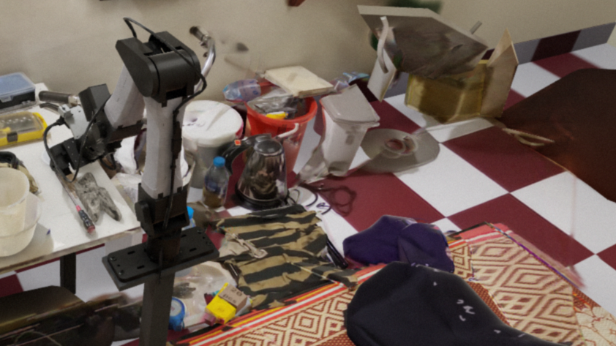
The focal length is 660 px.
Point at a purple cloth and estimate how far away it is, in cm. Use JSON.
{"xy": [376, 245], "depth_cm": 174.8}
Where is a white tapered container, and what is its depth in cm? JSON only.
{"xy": [342, 117], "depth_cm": 198.5}
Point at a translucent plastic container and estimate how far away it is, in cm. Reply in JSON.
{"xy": [4, 208], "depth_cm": 115.7}
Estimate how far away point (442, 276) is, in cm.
161.5
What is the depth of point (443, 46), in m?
2.116
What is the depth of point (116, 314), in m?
1.529
